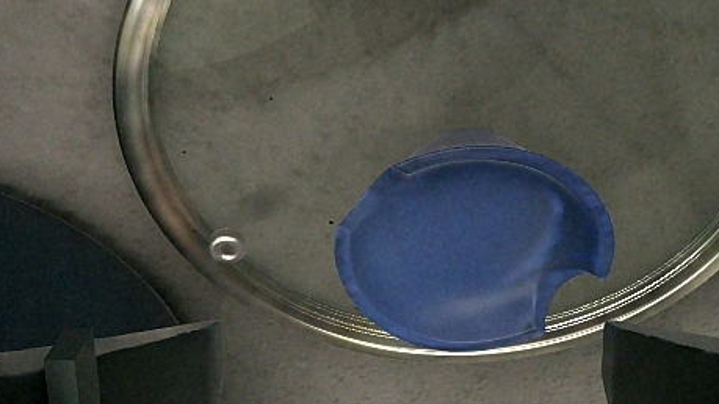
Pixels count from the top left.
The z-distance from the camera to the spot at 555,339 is 346 mm.
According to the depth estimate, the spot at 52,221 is 321 mm from the camera.
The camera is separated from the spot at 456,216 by 269 mm.
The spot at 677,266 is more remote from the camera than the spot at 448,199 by 64 mm.
